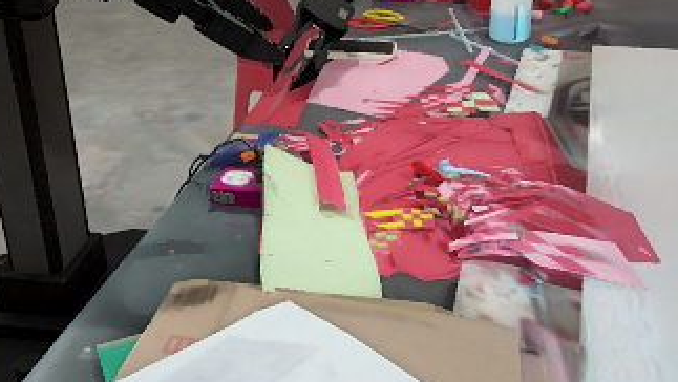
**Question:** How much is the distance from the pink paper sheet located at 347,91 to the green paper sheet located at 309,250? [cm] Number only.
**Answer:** 54

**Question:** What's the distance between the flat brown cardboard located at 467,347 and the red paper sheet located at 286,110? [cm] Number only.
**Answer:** 68

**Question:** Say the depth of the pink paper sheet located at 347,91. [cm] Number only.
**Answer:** 155

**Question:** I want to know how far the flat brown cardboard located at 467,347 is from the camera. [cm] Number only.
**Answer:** 89

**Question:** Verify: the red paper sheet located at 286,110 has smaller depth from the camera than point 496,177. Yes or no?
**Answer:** no

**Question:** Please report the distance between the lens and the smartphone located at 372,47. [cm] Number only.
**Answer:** 171

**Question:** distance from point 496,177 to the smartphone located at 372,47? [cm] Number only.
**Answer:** 56

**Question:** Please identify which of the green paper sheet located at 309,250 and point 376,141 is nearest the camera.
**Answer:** green paper sheet located at 309,250

